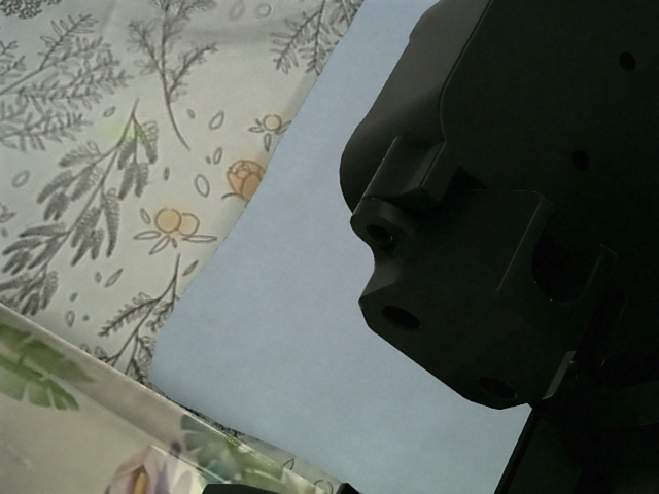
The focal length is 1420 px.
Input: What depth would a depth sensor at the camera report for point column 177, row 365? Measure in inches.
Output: Its depth is about 21.8 inches.
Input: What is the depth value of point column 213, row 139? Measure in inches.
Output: It's about 23.5 inches away.
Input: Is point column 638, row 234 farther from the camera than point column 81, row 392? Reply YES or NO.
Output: NO
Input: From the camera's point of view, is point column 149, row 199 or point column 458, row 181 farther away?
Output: Point column 149, row 199 is further.
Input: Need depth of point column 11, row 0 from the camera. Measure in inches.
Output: 23.8 inches or so.
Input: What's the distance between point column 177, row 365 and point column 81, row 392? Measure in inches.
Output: roughly 1.5 inches
